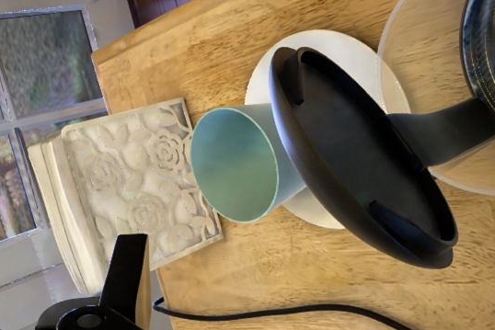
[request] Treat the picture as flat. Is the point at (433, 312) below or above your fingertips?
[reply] below
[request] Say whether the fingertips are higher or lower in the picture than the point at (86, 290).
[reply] higher
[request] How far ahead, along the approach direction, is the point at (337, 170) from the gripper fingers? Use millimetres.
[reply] approx. 63 millimetres
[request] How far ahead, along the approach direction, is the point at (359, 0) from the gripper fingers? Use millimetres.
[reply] approx. 385 millimetres
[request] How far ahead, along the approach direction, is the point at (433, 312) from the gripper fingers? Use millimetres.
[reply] approx. 326 millimetres
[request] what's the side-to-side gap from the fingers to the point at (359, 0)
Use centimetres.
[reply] right 10.0 centimetres
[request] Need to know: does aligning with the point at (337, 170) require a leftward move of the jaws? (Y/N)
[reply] N
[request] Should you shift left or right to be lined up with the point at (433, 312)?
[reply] right
